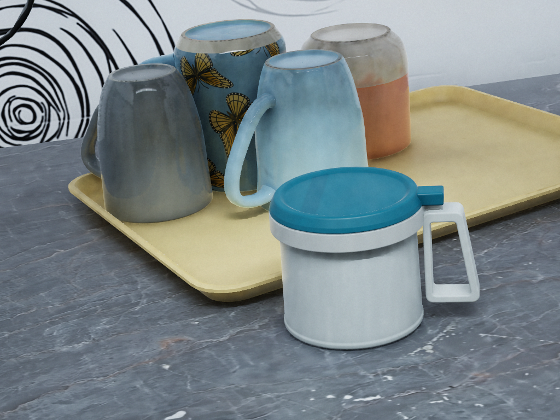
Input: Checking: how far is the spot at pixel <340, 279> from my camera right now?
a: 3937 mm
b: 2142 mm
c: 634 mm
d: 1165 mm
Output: c
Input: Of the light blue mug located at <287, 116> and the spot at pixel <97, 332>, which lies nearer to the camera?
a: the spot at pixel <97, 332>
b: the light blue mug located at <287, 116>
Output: a
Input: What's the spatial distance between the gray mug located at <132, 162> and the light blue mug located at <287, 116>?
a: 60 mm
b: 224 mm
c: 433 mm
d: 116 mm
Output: d
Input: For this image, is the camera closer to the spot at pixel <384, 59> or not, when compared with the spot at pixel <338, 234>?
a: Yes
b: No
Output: b
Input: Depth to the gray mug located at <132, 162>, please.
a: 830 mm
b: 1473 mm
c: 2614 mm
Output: a
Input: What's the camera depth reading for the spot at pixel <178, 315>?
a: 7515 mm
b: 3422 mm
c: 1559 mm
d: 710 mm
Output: d
